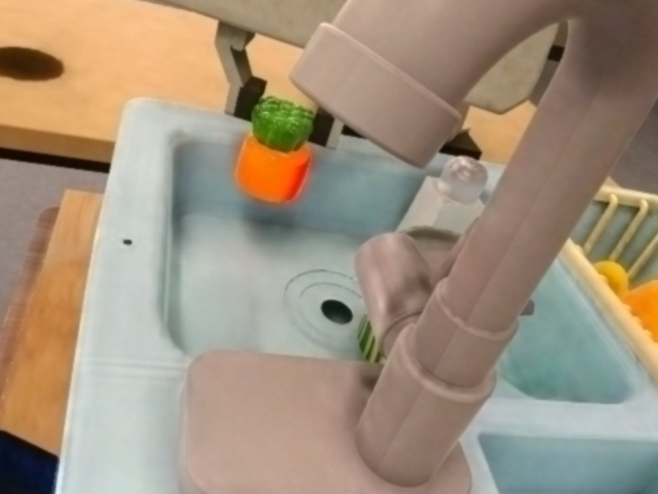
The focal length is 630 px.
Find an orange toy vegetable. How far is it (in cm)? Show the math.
Location: (278, 170)
Edge pixels: (263, 199), (291, 101)
Size in the image = sqrt((291 - 263)**2 + (199 - 101)**2) = 102 px
Actual size ~ 5.0 cm
Depth = focal length * actual size / size in the image = 630 * 5.0 / 102 = 30.9 cm
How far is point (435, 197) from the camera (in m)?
0.363
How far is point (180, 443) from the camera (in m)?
0.178
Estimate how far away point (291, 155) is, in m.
0.307
